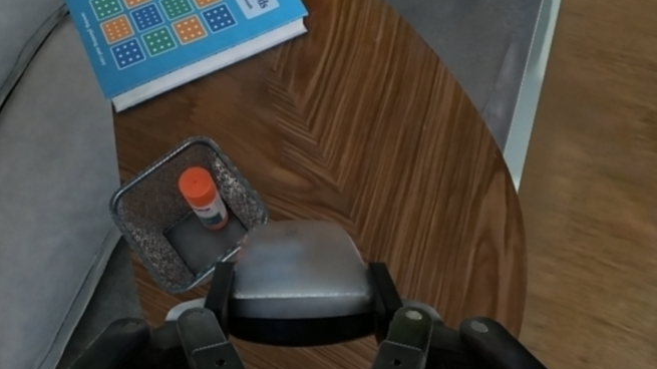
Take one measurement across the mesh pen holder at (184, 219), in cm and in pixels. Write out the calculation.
True size ≈ 9.9 cm
Edge pixels: (136, 254), (243, 177)
Size in pixels = √((243 - 136)² + (254 - 177)²) = 132 px
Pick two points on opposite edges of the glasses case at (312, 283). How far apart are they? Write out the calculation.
True size ≈ 5.3 cm
Edge pixels: (230, 283), (371, 283)
Size in pixels = 371 - 230 = 141 px
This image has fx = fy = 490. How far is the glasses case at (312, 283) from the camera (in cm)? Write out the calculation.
Distance = focal length × true size / size in pixels = 490 × 5.3 / 141 = 18.4 cm
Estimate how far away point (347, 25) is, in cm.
57.5
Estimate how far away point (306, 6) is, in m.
0.586
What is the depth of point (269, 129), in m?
0.524
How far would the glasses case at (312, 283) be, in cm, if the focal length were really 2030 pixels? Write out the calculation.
Distance = focal length × true size / size in pixels = 2030 × 5.3 / 141 = 76.3 cm
